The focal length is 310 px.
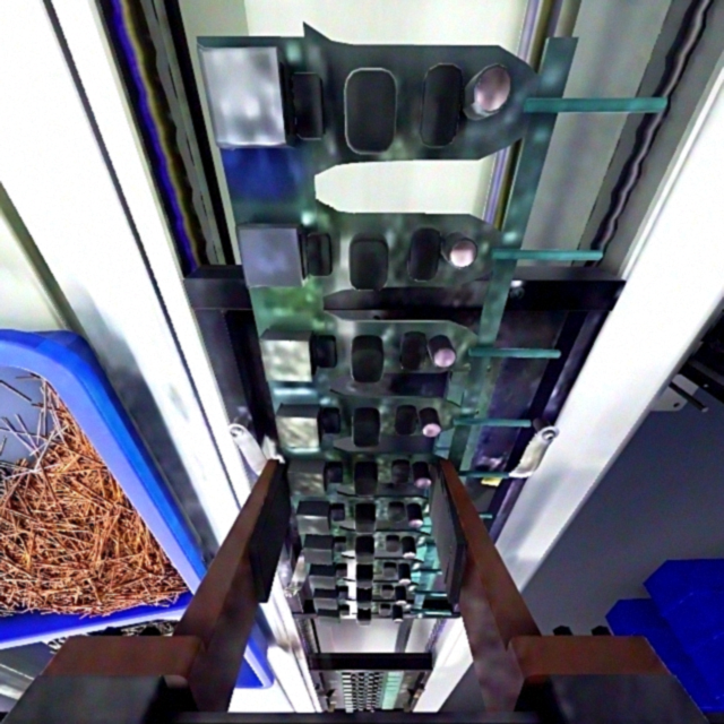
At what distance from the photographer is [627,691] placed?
2.12 inches

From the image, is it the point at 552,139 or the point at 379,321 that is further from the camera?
the point at 552,139

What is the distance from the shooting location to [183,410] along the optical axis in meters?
0.164

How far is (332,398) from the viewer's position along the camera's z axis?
0.343 feet

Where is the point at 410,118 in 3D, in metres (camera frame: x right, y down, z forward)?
(0.010, -0.050, 0.063)

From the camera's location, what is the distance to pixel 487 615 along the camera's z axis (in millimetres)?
74

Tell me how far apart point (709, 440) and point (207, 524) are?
1.966m

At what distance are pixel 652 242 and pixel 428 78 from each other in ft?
0.365

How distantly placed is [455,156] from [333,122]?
27mm

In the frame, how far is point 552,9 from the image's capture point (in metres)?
0.139

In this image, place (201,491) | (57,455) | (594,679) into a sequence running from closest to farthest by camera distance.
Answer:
(594,679) → (57,455) → (201,491)

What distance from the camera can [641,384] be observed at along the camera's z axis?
152mm

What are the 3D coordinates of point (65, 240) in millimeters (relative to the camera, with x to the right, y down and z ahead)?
(-112, -46, 116)

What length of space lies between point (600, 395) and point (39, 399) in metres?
0.274

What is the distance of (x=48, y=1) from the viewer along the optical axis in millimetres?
84

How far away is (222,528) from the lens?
231 mm

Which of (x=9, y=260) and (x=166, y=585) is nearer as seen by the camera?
(x=9, y=260)
